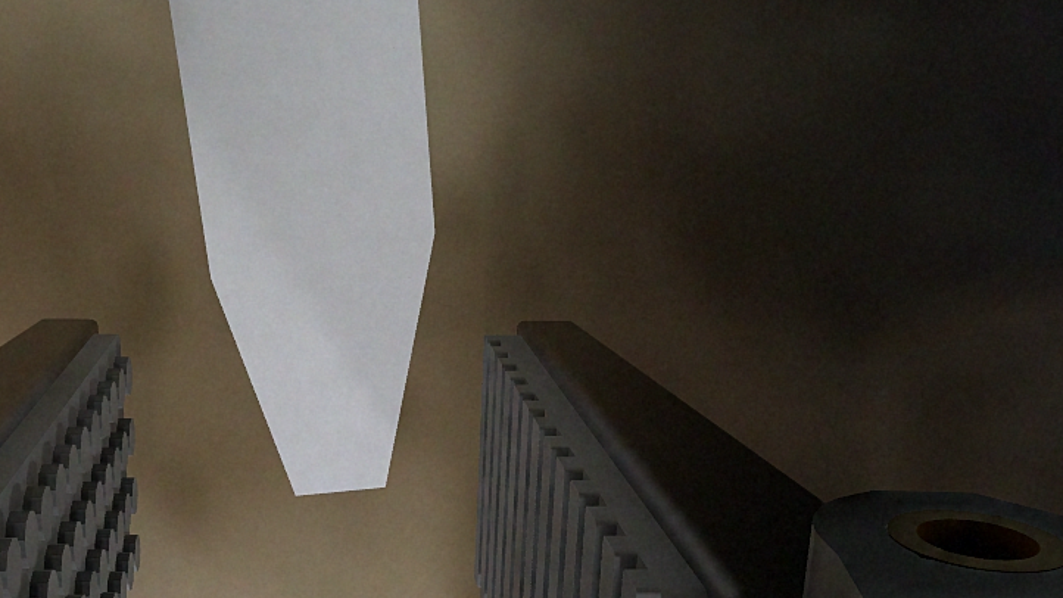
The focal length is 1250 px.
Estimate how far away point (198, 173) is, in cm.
10.2
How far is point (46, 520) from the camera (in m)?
0.07
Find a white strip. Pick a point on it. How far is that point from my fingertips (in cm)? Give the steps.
Where the fingertips would meet: at (308, 464), depth ≈ 10.5 cm
White strip: at (317, 121), depth ≈ 10.1 cm
Ahead = object depth - fingertip depth = 10.1 - 10.5 = -0.4 cm
Right of the fingertips ≈ 0.1 cm
Down from the fingertips ≈ -2.8 cm
Distance = sqrt(ahead^2 + right^2 + down^2) = sqrt((-0.4)^2 + 0.1^2 + (-2.8)^2) = 2.8 cm
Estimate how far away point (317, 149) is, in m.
0.10
